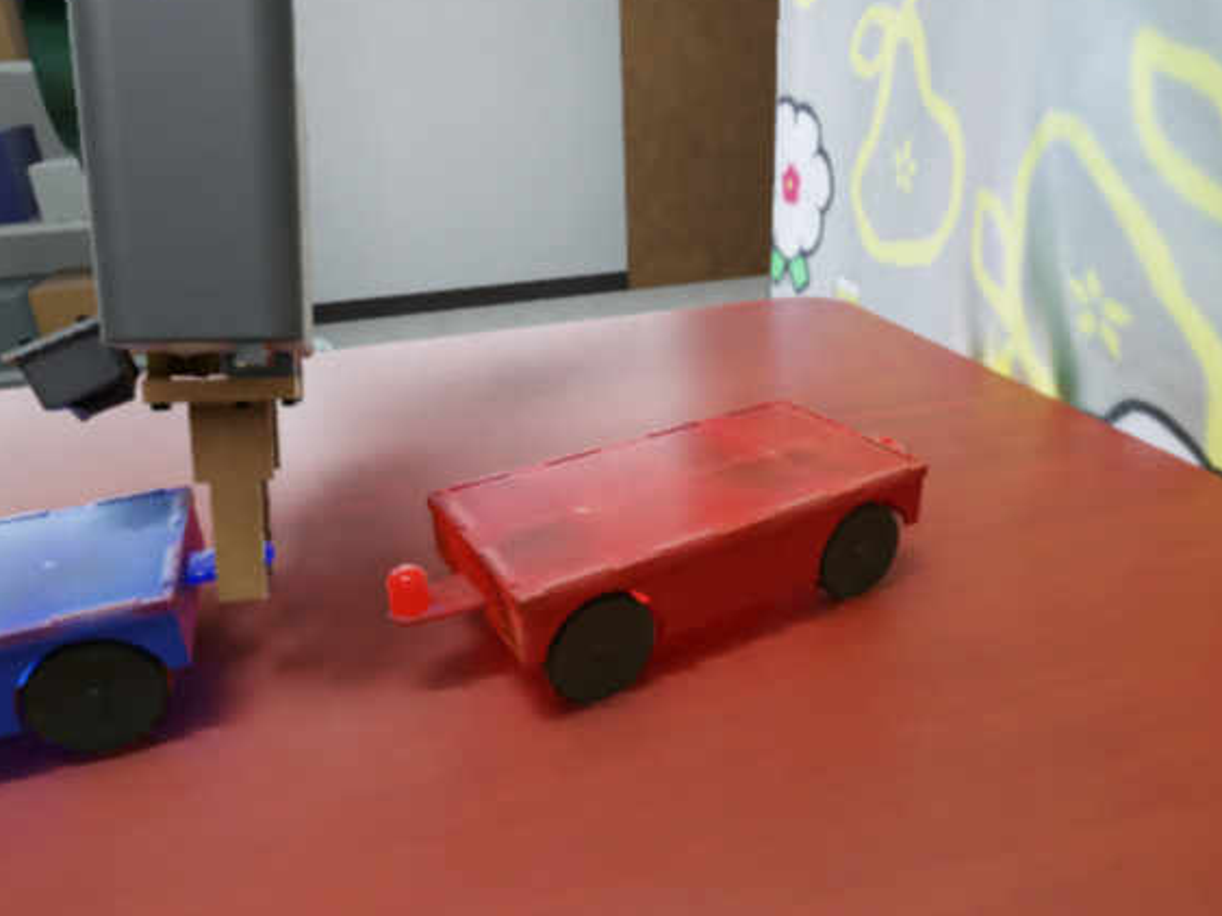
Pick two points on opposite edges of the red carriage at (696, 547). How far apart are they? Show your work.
Real span ≈ 17.1 cm
Endpoints: (406, 625), (922, 487)
Span in the image = sqrt((922 - 406)^2 + (625 - 487)^2) = 534 px
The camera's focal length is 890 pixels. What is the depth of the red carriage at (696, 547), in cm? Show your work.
Depth = focal length * real span / span in the image = 890 * 17.1 / 534 = 28.5 cm
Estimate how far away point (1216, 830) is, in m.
0.21
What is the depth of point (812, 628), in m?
0.29
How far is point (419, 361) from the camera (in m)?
0.56
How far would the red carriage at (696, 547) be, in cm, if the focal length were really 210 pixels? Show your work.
Depth = focal length * real span / span in the image = 210 * 17.1 / 534 = 6.7 cm
